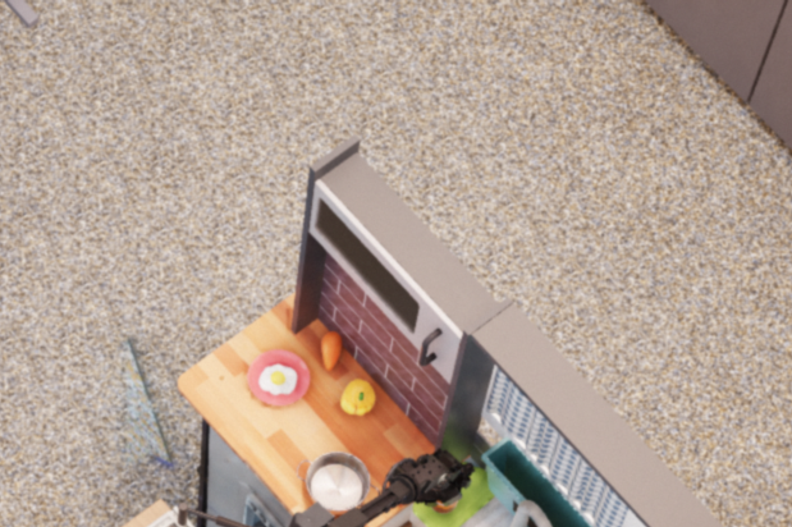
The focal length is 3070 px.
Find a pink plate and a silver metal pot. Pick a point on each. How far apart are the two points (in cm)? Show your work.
Pink plate: pixel (303, 380), depth ≈ 474.3 cm
Silver metal pot: pixel (337, 470), depth ≈ 469.6 cm
Difference across the image ≈ 14.8 cm
Depth difference = 474.3 - 469.6 = 4.7 cm
Distance = √(difference across the image² + depth difference²) = √(14.8² + 4.7²) = 15.5 cm
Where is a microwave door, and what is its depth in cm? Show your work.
Location: (410, 303)
Edge pixels: (312, 209), (455, 363)
Size in the image = √((455 - 312)² + (363 - 209)²) = 210 px
Real size ≈ 31.2 cm
Depth = focal length · real size / size in the image = 3070 · 31.2 / 210 = 456.1 cm
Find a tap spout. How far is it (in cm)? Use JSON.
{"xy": [543, 521], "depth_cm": 442.9}
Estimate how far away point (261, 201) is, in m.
5.470
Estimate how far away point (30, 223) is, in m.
5.427
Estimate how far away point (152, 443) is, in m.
5.276
